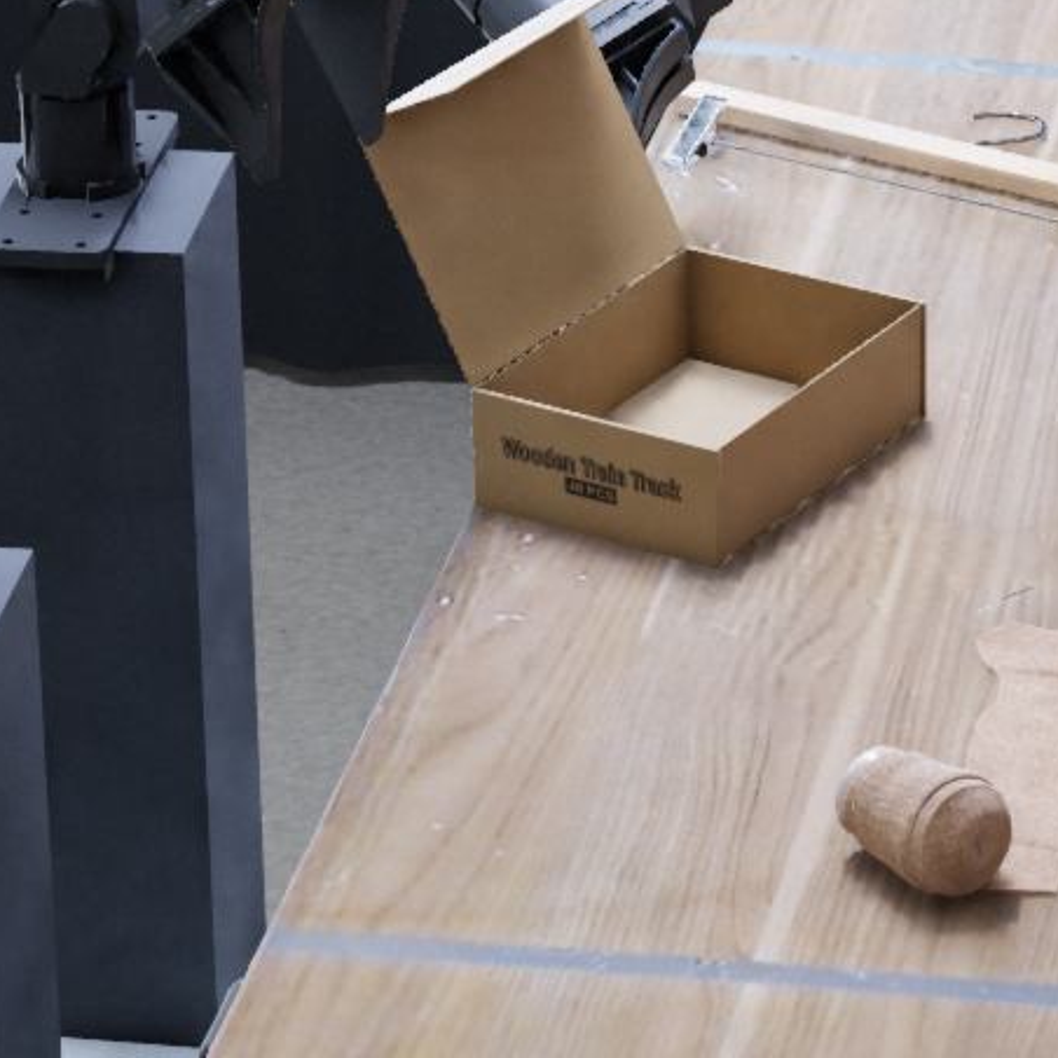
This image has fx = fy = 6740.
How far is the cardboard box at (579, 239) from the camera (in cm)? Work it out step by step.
Actual size ~ 27.6 cm
Endpoints: (451, 66), (786, 519)
Size in the image = sqrt((786 - 451)**2 + (519 - 66)**2) = 563 px
Distance from the camera = focal length * actual size / size in the image = 6740 * 27.6 / 563 = 330.4 cm
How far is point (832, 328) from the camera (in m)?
3.41
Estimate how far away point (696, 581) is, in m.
3.24
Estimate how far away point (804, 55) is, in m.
3.85
